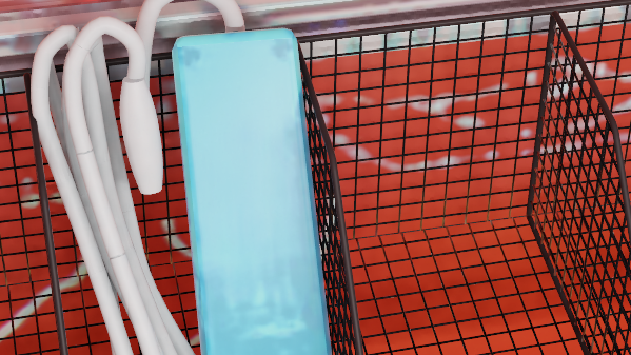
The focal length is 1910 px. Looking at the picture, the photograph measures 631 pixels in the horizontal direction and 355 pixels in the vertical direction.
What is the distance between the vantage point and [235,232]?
754 mm

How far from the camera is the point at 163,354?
75.8 cm

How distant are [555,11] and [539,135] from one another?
0.231ft

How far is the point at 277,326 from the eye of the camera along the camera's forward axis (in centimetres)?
75.9

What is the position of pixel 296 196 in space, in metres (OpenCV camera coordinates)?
(-0.007, 0.007, 0.754)

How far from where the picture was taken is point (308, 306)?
759 mm

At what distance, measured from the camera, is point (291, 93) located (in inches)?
29.51

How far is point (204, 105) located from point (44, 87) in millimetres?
62

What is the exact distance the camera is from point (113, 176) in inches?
29.72

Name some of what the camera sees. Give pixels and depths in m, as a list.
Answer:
- light blue block [244,204]: 0.753 m

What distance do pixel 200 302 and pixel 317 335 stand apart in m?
0.048

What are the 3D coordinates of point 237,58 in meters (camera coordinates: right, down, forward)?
(-0.030, -0.047, 0.747)

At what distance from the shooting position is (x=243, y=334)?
75.9 centimetres

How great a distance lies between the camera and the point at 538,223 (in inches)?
34.31

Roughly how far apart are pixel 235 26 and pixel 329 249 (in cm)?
9.6
